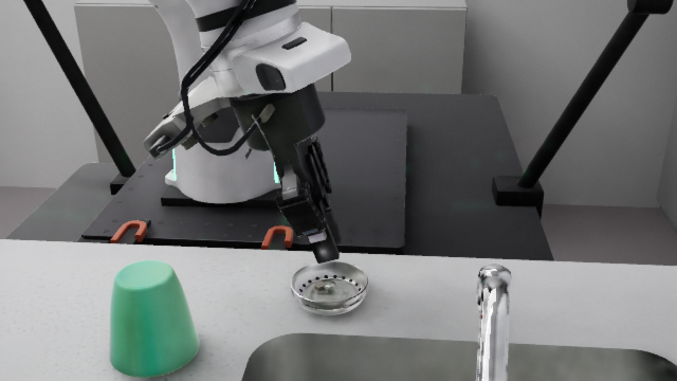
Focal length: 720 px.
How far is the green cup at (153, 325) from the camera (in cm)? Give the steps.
True size ≈ 9.9 cm
Opposite edges: (153, 260), (153, 376)
Apparent size = 376 − 260 = 116 px
Distance from the camera = focal length × true size ÷ apparent size = 720 × 9.9 ÷ 116 = 61.4 cm
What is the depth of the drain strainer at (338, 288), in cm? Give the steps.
True size ≈ 7.5 cm
Opposite edges: (291, 288), (367, 288)
Apparent size = 367 − 291 = 76 px
Distance from the camera = focal length × true size ÷ apparent size = 720 × 7.5 ÷ 76 = 71.1 cm
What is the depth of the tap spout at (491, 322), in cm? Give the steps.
True size ≈ 1.8 cm
Opposite edges: (479, 322), (508, 322)
Apparent size = 508 − 479 = 29 px
Distance from the camera = focal length × true size ÷ apparent size = 720 × 1.8 ÷ 29 = 44.7 cm
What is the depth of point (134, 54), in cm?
225.7
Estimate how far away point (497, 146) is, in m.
1.295
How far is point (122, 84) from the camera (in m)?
2.303
